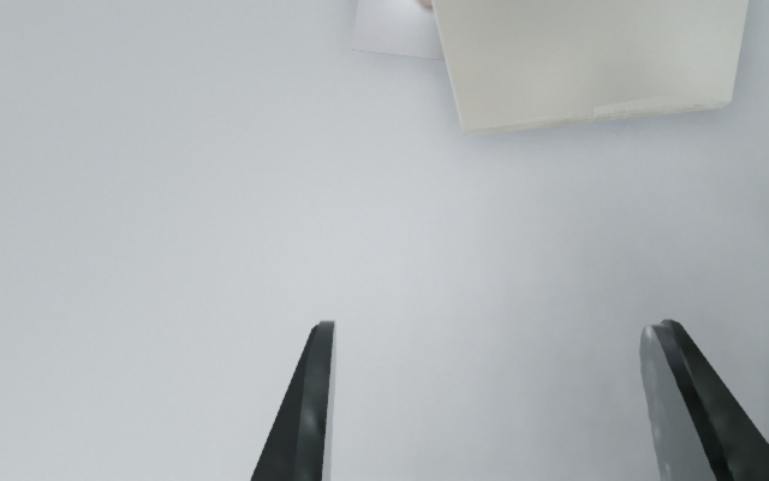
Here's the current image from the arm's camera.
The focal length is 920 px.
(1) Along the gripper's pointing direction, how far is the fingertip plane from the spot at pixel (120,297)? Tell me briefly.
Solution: Approximately 0.073 m.
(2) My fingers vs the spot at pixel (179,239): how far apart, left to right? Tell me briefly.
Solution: 0.061 m to the left.
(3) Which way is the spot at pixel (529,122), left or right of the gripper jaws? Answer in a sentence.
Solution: I'm going with right.
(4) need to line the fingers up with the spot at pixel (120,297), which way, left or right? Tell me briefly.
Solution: Looks like left.
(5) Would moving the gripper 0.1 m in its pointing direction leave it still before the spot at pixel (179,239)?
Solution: No
